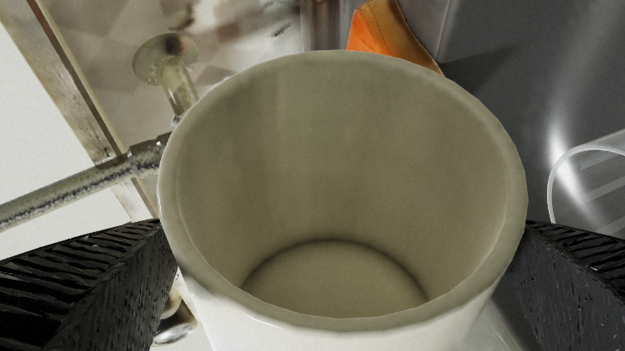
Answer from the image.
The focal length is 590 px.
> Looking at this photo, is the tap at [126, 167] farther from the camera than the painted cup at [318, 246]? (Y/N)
Y
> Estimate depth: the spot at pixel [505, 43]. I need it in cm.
37.2 cm
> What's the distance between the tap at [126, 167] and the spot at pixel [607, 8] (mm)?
301 mm
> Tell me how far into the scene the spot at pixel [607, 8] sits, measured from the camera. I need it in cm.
35.4 cm
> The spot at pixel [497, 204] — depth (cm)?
13.0 cm
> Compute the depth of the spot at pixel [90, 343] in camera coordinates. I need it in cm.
9.0 cm
